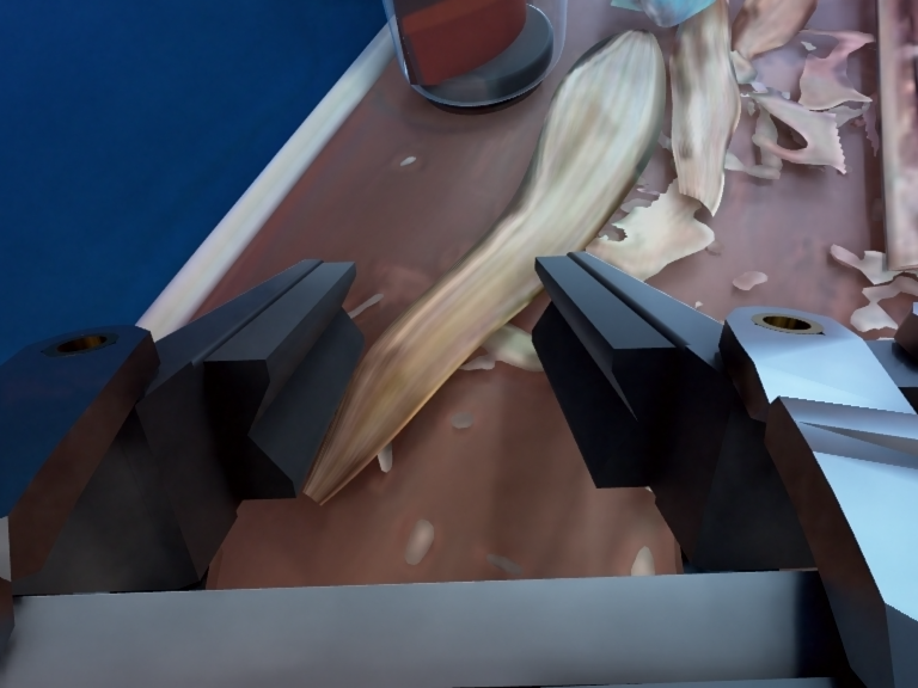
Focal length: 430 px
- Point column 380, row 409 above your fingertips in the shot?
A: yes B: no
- B
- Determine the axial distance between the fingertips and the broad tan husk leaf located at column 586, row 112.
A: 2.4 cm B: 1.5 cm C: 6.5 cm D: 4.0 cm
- D
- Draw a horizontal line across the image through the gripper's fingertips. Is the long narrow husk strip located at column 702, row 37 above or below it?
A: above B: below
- A
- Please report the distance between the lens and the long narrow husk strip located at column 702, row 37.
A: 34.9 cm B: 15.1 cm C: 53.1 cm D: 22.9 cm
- B
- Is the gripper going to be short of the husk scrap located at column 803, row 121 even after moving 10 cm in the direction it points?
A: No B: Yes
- A
